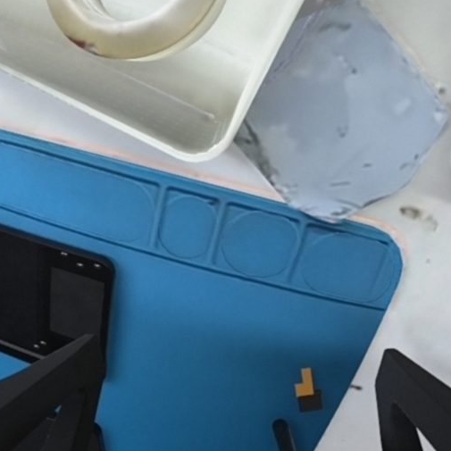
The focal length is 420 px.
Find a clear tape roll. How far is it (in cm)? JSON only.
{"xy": [131, 39], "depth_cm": 12.4}
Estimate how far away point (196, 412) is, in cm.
19.4
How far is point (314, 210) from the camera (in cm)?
16.1
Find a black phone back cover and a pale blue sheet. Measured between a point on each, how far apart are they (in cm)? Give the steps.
Black phone back cover: at (22, 301), depth ≈ 17.8 cm
Pale blue sheet: at (334, 77), depth ≈ 14.6 cm
Offset in the image plane ≈ 16.7 cm
Depth offset = 17.8 − 14.6 = 3.2 cm
Total distance = √(offset in the image plane² + depth offset²) = √(16.7² + 3.2²) = 17.0 cm
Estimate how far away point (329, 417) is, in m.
0.192
